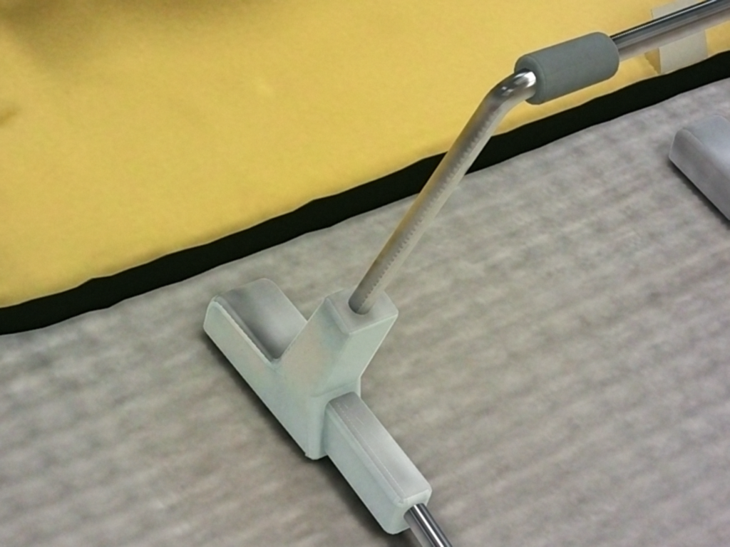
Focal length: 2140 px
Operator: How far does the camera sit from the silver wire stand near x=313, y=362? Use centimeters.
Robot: 45.3 centimetres.
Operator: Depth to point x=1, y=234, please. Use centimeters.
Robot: About 49.2 centimetres.
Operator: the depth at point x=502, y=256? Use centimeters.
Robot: It's about 52.6 centimetres away.
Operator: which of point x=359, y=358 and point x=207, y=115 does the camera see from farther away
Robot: Farther: point x=207, y=115
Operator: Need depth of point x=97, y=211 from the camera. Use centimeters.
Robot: Its depth is about 50.4 centimetres.
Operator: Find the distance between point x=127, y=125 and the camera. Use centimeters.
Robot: About 52.6 centimetres.
